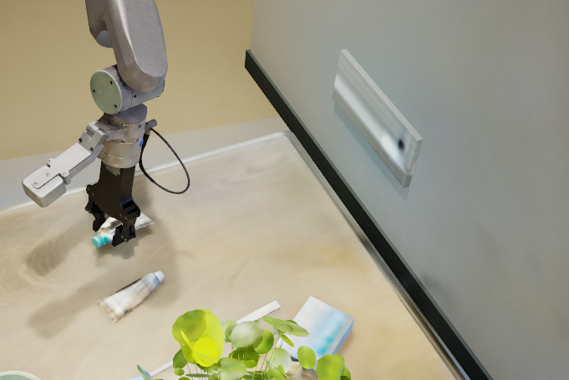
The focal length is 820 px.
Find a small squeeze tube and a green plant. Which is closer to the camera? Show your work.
Small squeeze tube: at (146, 283), depth ~ 121.5 cm
Green plant: at (251, 336), depth ~ 90.3 cm
Depths: 90.3 < 121.5
Answer: green plant
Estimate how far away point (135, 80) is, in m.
1.03
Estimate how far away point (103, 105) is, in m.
1.07
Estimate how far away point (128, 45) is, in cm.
102.4
